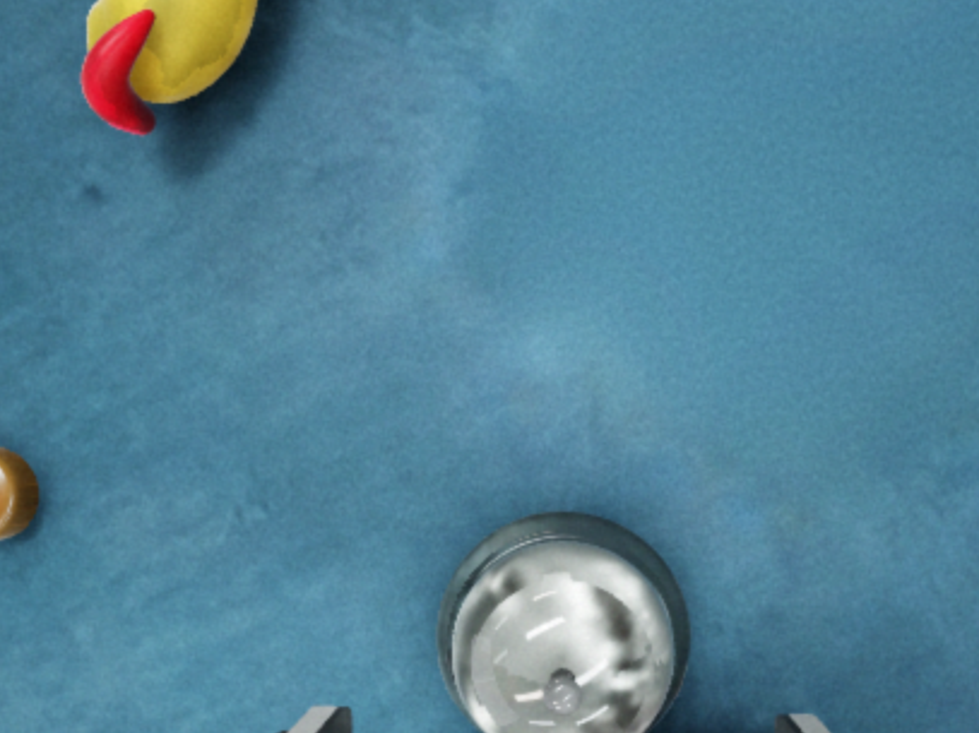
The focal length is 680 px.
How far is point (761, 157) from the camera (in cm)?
21.1
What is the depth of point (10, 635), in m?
0.224
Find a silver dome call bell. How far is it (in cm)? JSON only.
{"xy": [540, 652], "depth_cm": 18.0}
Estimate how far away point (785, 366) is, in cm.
21.4
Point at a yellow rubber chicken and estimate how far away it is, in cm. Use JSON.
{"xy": [150, 8], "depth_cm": 18.0}
